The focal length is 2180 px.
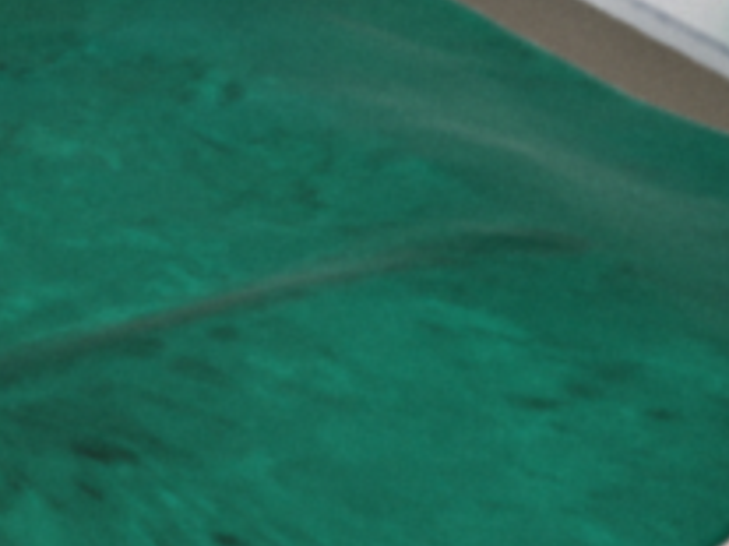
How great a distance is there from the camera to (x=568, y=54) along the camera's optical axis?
346.1 cm

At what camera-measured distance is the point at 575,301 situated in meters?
1.83

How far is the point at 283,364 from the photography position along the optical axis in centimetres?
173.5

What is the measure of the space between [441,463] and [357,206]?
1.170ft

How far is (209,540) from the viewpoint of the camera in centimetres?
157.3

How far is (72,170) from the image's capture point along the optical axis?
197.3 centimetres

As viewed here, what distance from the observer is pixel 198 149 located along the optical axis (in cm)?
202.6

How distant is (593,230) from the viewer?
1947 millimetres

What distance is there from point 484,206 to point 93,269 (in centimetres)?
35.8

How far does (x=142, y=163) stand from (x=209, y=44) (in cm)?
23.9

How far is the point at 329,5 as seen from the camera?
232.9cm

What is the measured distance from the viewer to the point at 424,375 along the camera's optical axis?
1.74 m

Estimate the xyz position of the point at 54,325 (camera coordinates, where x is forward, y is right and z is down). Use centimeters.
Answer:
(177.5, -25.0, 4.3)

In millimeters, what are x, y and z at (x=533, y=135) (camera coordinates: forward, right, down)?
(2147, 167, -136)

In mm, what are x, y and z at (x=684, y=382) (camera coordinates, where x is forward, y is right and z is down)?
(1756, 260, 89)
